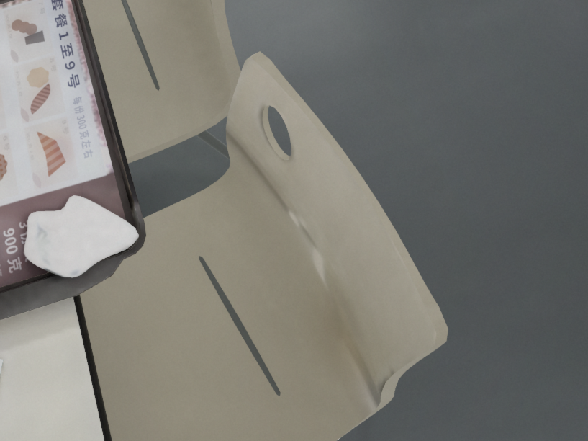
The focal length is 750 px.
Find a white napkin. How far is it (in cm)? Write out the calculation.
Location: (47, 239)
Edges: (28, 259), (112, 212)
Size in the image = √((112 − 28)² + (259 − 212)²) = 96 px
Physical size ≈ 10.5 cm
Distance from the camera = focal length × physical size / size in the image = 750 × 10.5 / 96 = 82.0 cm
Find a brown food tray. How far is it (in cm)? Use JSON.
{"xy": [40, 292], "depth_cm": 79.7}
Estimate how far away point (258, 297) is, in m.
1.127
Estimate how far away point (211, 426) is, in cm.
106.1
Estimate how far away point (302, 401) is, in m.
1.072
